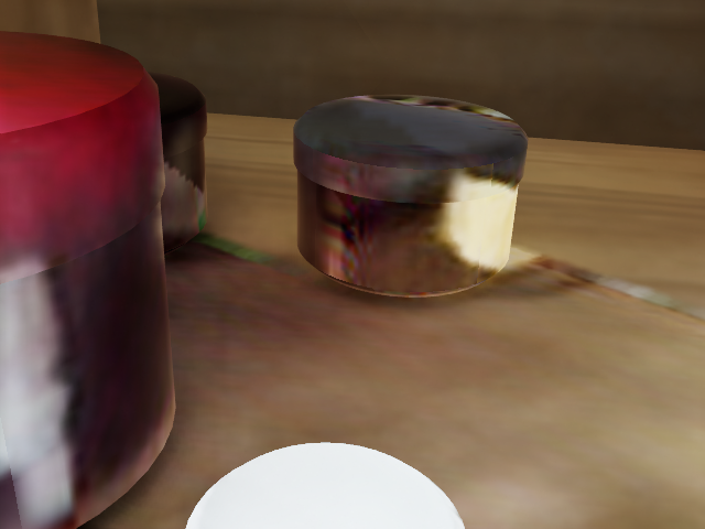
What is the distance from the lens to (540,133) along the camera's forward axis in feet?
1.070

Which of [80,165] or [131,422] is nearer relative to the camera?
[80,165]

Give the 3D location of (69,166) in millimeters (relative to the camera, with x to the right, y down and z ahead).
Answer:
(-35, -12, 102)

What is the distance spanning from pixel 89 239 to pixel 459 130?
0.384ft

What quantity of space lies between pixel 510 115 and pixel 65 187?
248 mm

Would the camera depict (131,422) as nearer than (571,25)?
Yes

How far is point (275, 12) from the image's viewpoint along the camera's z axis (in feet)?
1.053

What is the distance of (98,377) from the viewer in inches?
4.64

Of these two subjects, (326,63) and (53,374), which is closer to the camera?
(53,374)

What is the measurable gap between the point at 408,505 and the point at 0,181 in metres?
0.060

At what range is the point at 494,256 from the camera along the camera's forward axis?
20.3 cm

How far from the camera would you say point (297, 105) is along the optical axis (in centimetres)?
33.6

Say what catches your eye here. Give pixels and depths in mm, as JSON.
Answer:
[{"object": "small round jar", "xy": [421, 169], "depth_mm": 182}]

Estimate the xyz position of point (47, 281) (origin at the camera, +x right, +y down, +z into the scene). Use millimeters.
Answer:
(-39, 2, 106)

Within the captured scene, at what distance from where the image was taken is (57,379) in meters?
0.112

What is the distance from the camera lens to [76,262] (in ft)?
0.356

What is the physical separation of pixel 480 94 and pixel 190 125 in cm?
15.1

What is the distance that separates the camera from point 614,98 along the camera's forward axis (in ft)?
1.036
